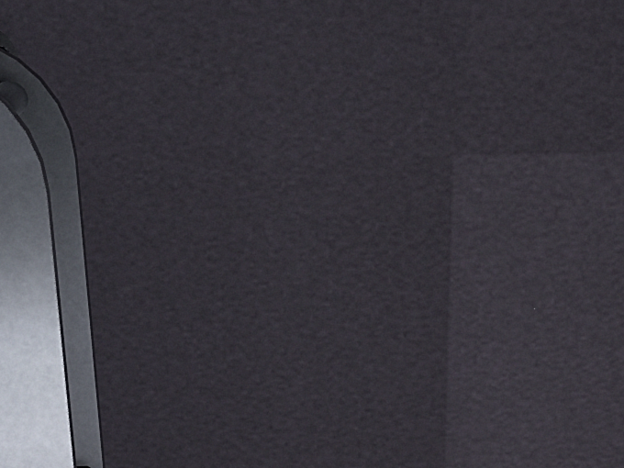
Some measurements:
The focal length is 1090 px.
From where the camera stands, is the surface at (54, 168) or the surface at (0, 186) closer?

the surface at (0, 186)

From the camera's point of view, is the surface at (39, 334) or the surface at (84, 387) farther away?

the surface at (84, 387)

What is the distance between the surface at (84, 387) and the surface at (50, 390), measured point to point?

91 millimetres

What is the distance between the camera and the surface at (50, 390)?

564 millimetres

